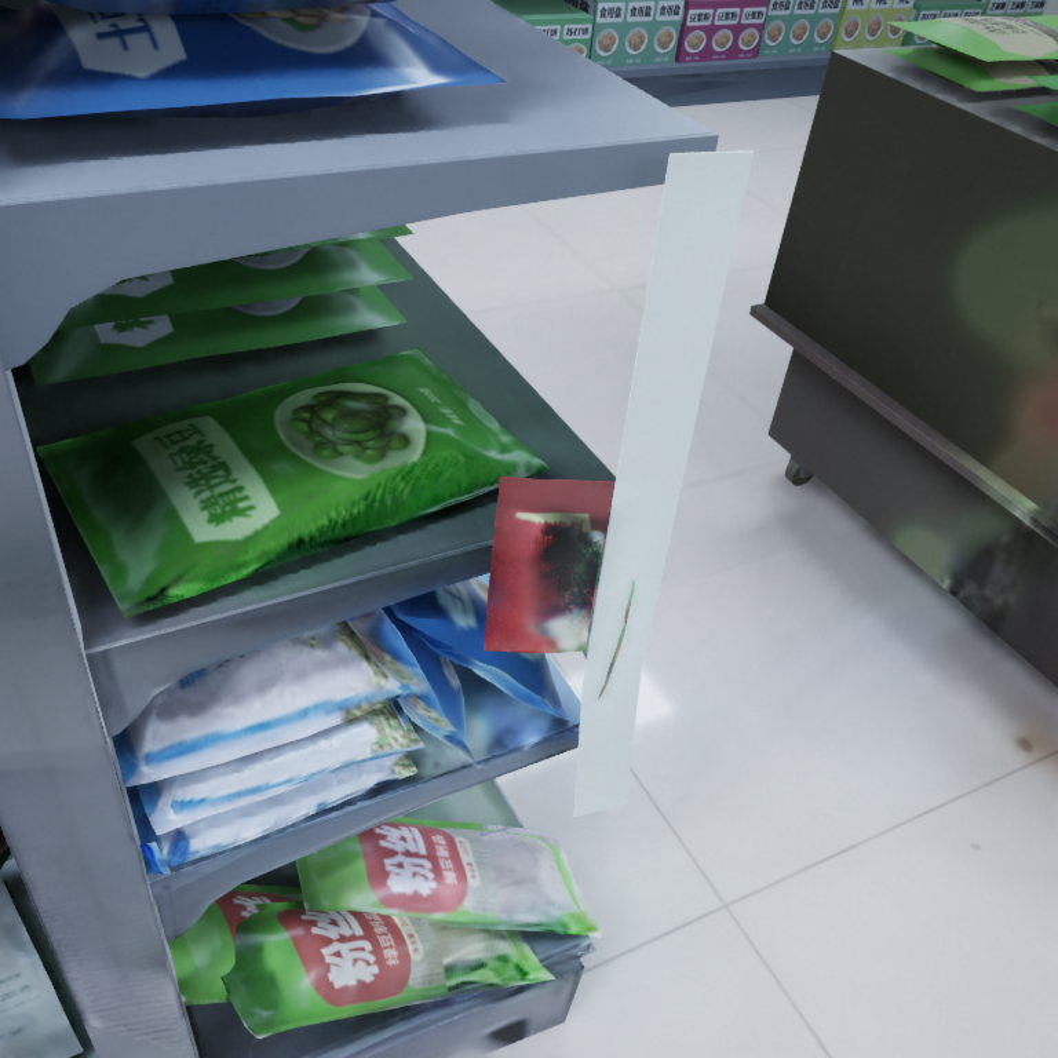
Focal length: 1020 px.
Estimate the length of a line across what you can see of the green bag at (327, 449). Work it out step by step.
Physical size ≈ 29.5 cm
Endpoints: (80, 533), (477, 400)
Size in the image = √((477 − 80)² + (533 − 400)²) = 419 px
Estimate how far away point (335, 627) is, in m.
0.741
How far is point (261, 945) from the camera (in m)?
0.905
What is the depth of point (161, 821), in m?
0.703
